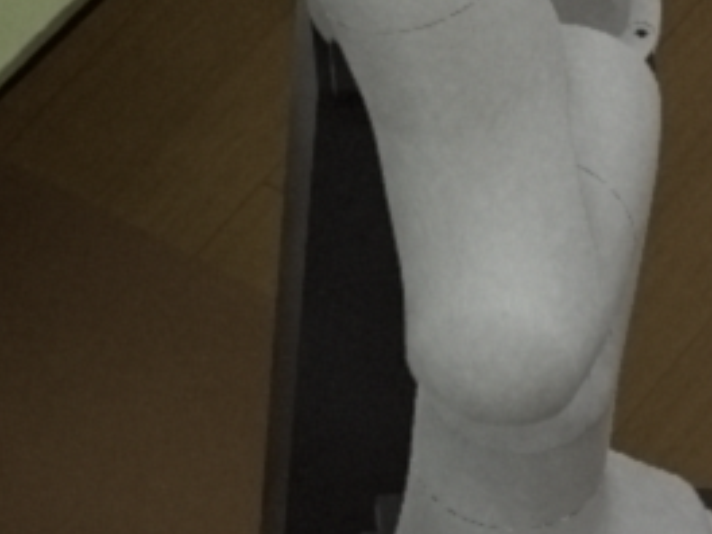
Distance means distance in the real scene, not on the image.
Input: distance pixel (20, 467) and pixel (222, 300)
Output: 0.8 ft
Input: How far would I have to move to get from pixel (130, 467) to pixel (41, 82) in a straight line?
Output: 1.3 ft
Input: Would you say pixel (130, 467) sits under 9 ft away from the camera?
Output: no
